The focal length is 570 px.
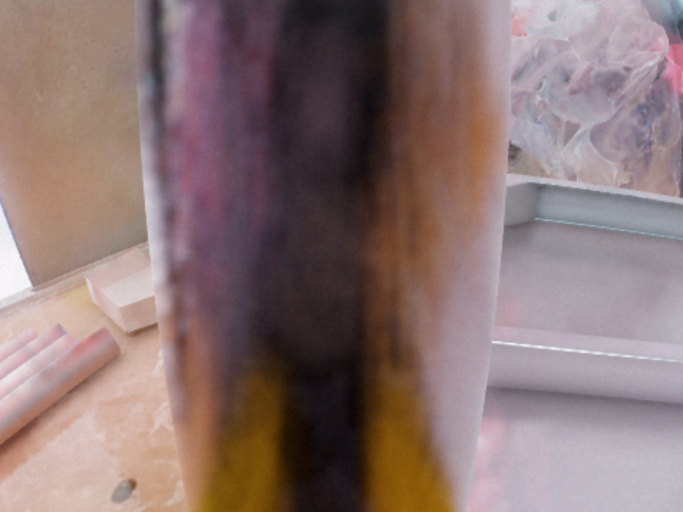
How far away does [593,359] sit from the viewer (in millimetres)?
240

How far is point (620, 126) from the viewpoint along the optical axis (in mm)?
582

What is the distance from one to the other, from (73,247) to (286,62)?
87.0cm

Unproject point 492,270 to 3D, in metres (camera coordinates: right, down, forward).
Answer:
(0.012, 0.001, 0.045)

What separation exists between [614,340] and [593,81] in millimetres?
418

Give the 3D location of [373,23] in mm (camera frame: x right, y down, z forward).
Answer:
(2, -14, 33)

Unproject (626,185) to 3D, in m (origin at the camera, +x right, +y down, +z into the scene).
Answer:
(0.332, -0.087, 0.605)

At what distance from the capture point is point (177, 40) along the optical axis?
36mm

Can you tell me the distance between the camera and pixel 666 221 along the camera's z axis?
0.459 m

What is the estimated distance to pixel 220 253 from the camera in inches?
1.51

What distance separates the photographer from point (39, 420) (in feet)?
1.488

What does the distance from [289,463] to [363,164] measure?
0.023 metres

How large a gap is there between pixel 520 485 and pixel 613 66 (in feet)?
1.641

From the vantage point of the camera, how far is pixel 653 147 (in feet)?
1.813

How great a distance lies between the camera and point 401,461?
4.3 cm

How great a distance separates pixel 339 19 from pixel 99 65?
0.854 metres

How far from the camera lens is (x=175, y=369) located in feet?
0.150

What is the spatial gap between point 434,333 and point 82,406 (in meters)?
0.506
